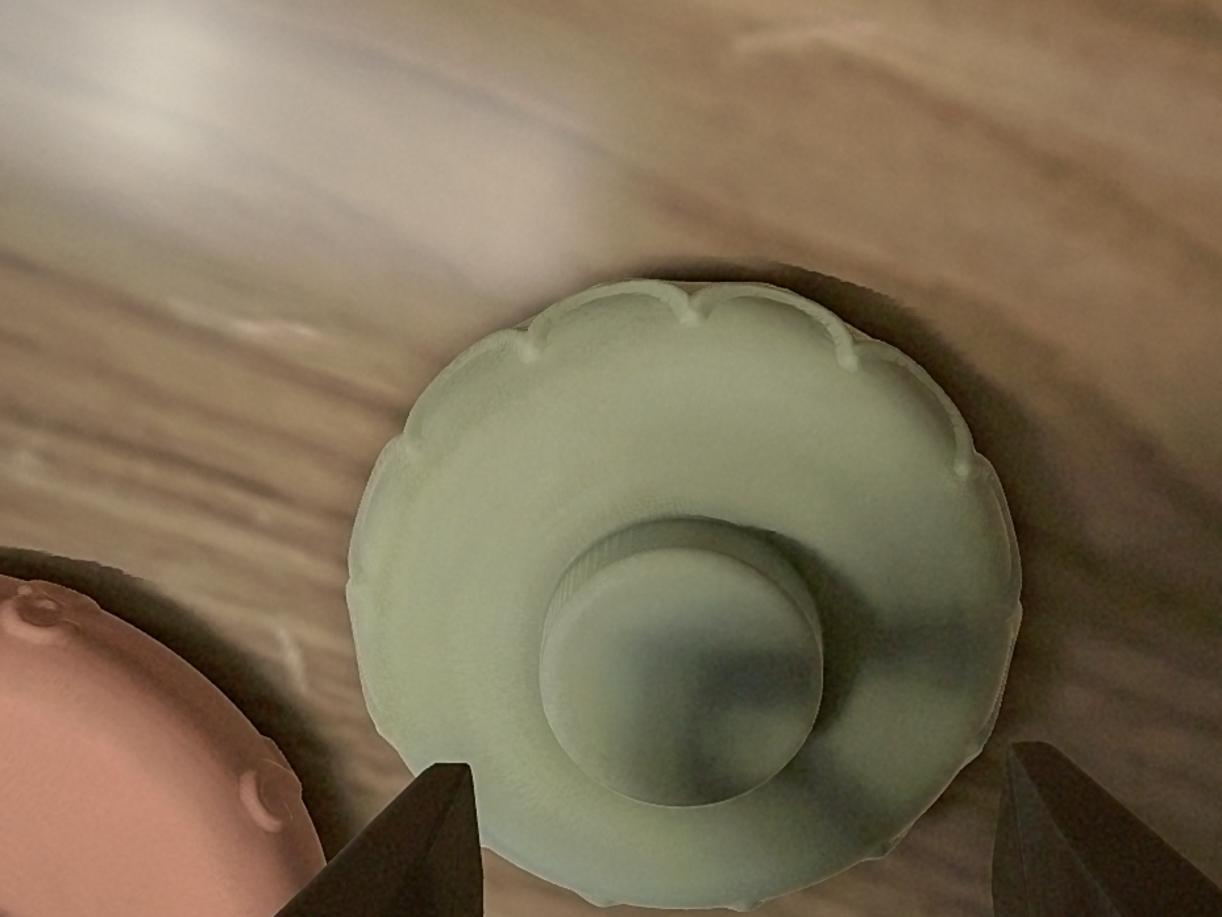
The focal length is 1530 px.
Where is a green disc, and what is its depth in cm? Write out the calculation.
Position in the image: (798, 596)
Edge pixels: (347, 583), (1021, 606)
Size in pixels = √((1021 − 347)² + (606 − 583)²) = 674 px
Actual size ≈ 6.5 cm
Distance from the camera = focal length × actual size ÷ size in pixels = 1530 × 6.5 ÷ 674 = 14.8 cm
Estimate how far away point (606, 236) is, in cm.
15.1
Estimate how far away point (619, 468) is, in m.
0.14
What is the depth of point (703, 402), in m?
0.14
